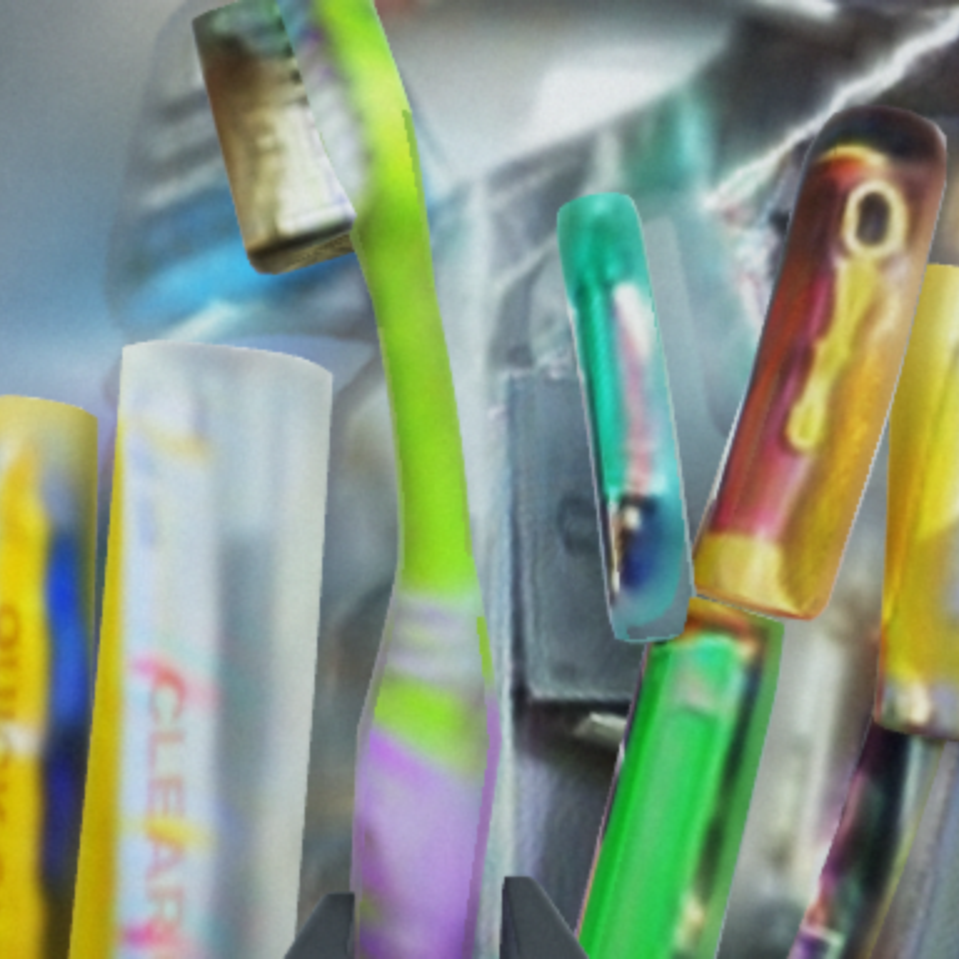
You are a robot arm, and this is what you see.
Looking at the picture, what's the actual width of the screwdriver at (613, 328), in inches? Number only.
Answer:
0.5
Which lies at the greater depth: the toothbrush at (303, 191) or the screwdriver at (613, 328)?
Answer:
screwdriver
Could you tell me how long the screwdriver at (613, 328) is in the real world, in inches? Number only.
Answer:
2.7
